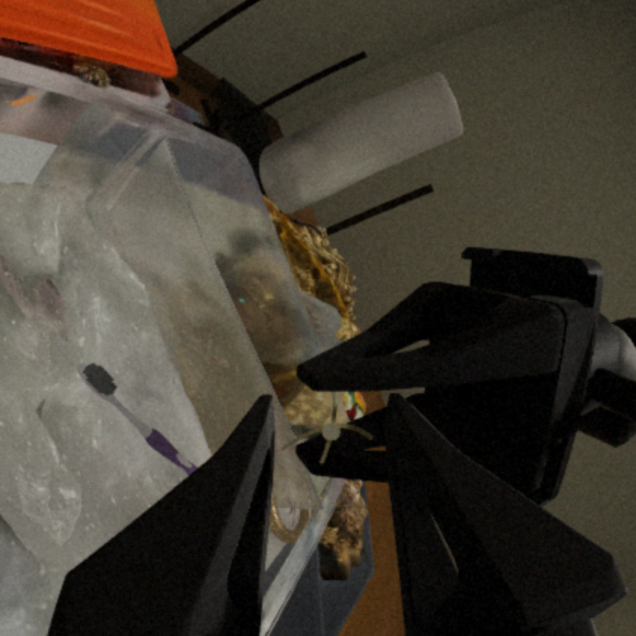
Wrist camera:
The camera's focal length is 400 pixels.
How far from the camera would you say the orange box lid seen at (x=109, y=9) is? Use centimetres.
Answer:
47.7 centimetres, roughly.
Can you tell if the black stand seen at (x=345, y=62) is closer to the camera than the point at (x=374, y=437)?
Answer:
No.
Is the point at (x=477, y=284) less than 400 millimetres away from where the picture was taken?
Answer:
Yes.
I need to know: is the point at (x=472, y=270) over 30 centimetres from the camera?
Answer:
No.
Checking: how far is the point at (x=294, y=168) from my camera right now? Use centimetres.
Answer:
It's about 100.7 centimetres away.
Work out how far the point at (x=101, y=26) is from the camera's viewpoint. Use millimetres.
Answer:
449 millimetres or so.
